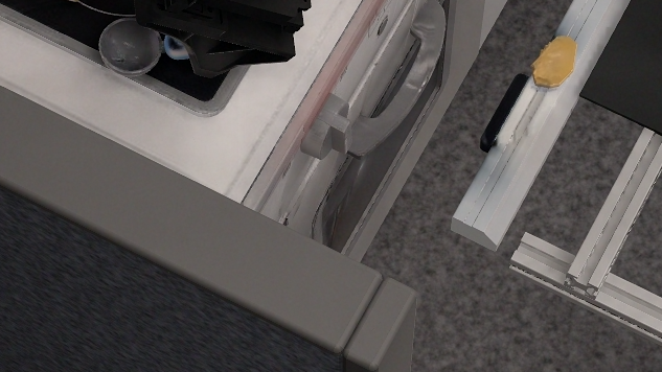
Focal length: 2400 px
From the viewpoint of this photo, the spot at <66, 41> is 1.42 m away.
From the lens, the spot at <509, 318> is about 2.03 m away.
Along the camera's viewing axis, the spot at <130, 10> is 1.43 m out.
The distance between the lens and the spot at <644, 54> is 1.41 m.
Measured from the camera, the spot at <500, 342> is 2.03 m away.
